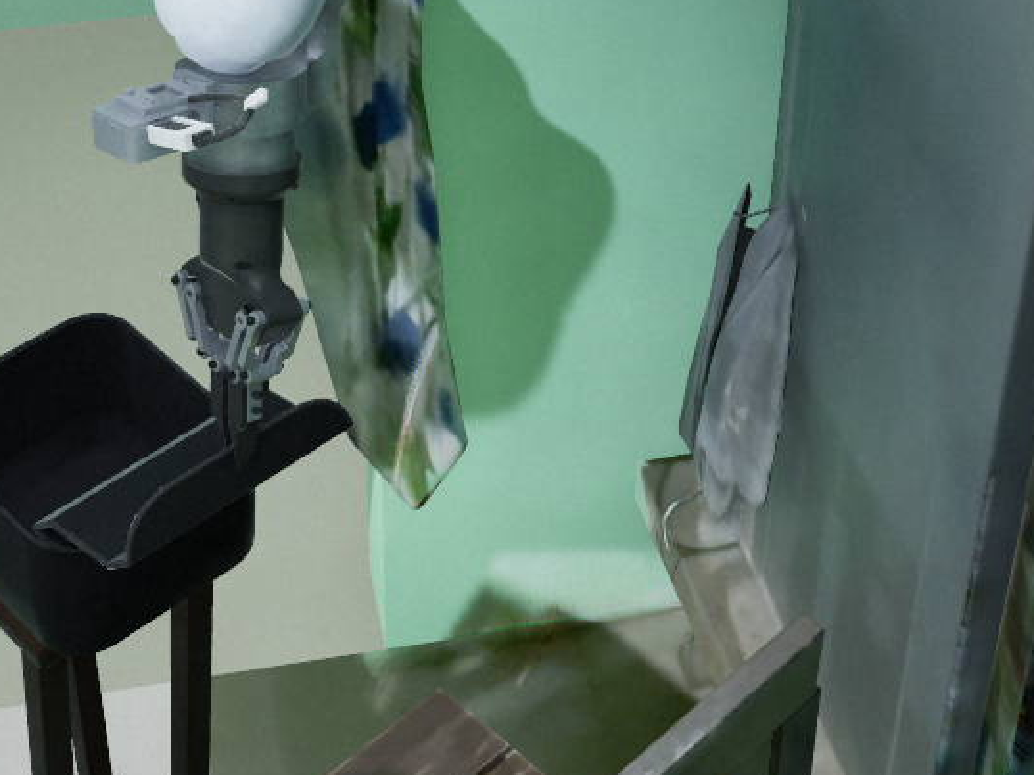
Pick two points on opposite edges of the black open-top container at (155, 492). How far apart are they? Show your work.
True size ~ 21.6 cm
Edges: (50, 330), (213, 581)
Apparent size = sqrt((213 - 50)**2 + (581 - 330)**2) = 299 px
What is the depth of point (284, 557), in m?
2.449
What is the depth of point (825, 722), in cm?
198.0
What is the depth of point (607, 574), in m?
2.366
